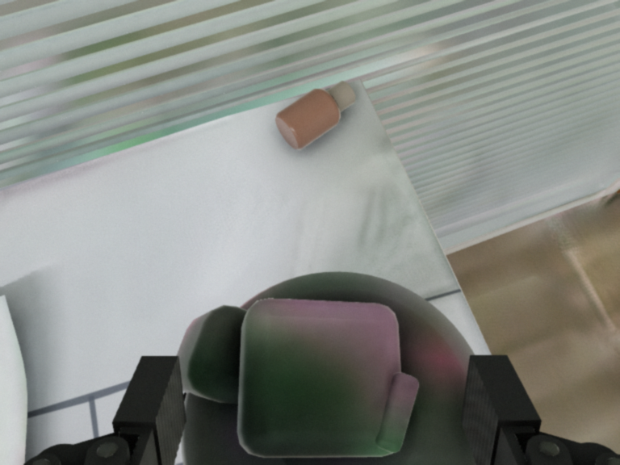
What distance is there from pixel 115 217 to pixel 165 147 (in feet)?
0.20

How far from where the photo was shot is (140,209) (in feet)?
1.23

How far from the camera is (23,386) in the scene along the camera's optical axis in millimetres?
310

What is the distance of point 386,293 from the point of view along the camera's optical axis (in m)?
0.16

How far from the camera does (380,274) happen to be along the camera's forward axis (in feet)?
1.18

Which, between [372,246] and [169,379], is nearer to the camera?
[169,379]

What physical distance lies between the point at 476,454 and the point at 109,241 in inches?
12.03

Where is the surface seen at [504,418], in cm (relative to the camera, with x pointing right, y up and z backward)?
(3.5, -3.4, -10.1)

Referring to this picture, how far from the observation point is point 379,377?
12.6cm

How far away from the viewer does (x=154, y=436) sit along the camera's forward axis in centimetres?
10.2

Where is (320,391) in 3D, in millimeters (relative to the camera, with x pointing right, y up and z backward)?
(2, -35, -123)

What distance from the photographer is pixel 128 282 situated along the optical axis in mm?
358

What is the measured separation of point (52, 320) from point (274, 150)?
0.18 metres

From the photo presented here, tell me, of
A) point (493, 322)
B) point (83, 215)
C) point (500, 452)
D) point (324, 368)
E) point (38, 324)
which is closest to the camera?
point (500, 452)

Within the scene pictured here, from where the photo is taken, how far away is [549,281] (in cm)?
114.0

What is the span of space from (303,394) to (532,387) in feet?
3.51
